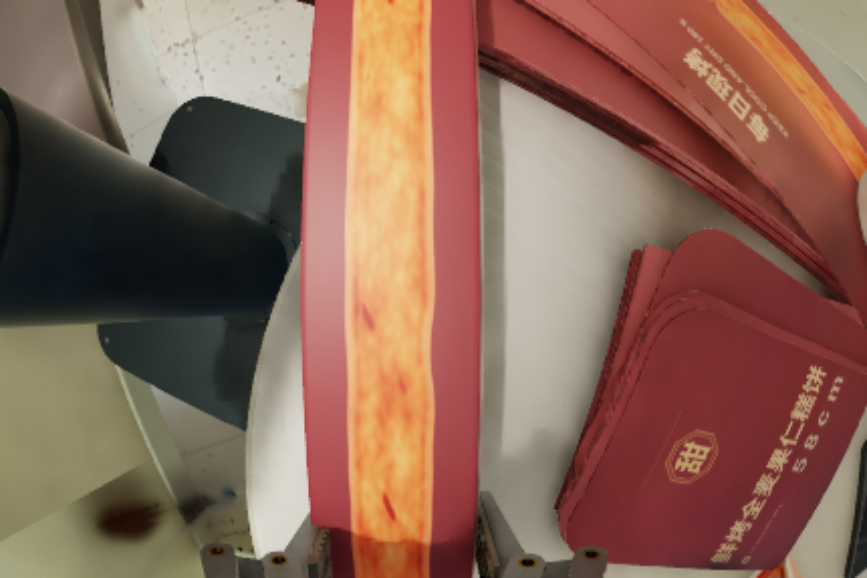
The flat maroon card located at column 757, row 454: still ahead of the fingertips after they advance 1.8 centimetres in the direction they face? yes
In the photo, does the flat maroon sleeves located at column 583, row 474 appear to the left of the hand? no
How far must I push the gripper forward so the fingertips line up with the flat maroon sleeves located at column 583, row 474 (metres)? 0.038
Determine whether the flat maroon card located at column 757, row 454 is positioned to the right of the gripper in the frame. yes
